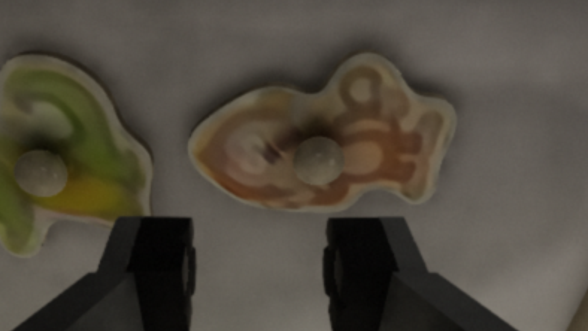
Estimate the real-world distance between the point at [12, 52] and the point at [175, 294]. 7.7 centimetres
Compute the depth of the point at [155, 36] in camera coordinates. 11.3 centimetres
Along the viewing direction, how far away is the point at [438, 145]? 13.2 centimetres
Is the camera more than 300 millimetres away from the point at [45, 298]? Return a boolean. False
